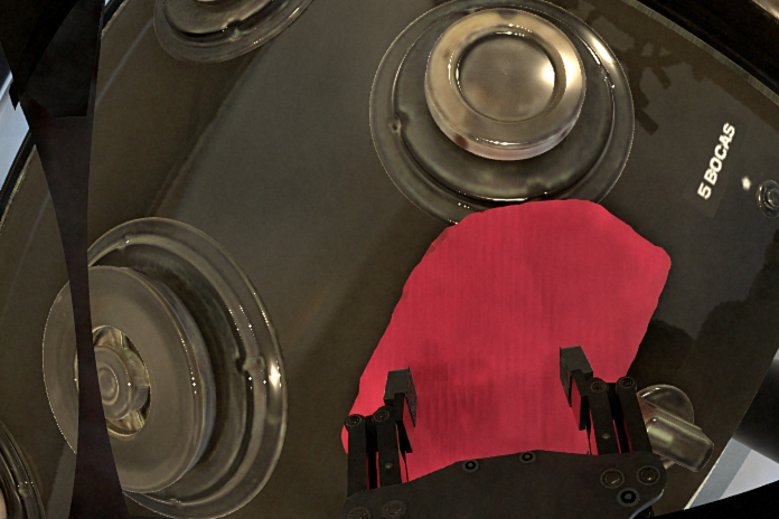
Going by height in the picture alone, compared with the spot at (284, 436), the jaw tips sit higher.
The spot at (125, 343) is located 20.6 centimetres from the end effector's fingertips.
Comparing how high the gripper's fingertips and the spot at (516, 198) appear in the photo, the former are lower.
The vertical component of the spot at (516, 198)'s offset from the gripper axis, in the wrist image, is 5.0 centimetres up.
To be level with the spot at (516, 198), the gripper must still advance 7.0 centimetres.
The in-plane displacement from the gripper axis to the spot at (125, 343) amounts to 20.1 centimetres left and 2.7 centimetres down.
